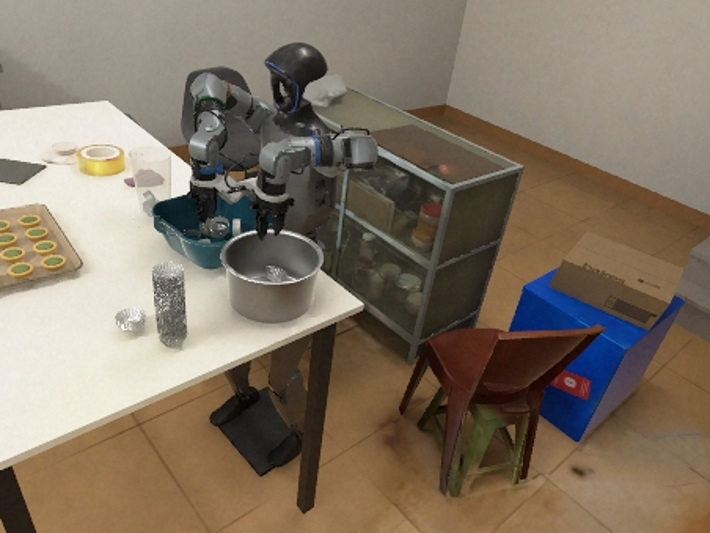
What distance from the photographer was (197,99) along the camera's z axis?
1.218 m

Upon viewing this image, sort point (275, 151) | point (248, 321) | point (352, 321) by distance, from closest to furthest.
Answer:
point (275, 151)
point (248, 321)
point (352, 321)

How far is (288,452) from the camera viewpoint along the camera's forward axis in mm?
1807

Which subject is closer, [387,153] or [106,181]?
[106,181]

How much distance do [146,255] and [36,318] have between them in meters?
0.290

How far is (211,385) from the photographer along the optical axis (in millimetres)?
2069

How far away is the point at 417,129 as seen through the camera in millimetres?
2297

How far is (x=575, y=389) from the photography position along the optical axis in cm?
196.1

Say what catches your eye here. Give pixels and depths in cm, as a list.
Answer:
- brown cardboard box (621,288): 186.4 cm
- reddish-brown chair (514,370): 155.1 cm
- silver round pot (239,263): 124.2 cm
- clear plastic jug (153,186): 138.5 cm
- green stool (481,430): 167.5 cm
- beige tray (58,236): 132.2 cm

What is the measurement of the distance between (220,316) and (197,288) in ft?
0.378

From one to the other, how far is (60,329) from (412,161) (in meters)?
1.308

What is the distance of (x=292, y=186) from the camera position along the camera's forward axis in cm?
138.4

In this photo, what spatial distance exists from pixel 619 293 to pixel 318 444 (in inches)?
45.45

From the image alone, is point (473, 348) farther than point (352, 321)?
No

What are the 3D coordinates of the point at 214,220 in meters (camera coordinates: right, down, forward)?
(-0.360, -0.117, 1.421)

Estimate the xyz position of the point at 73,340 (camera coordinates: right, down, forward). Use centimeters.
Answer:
(-53.6, 14.1, 105.5)

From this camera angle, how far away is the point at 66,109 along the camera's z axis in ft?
6.684

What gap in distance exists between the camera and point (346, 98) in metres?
2.569
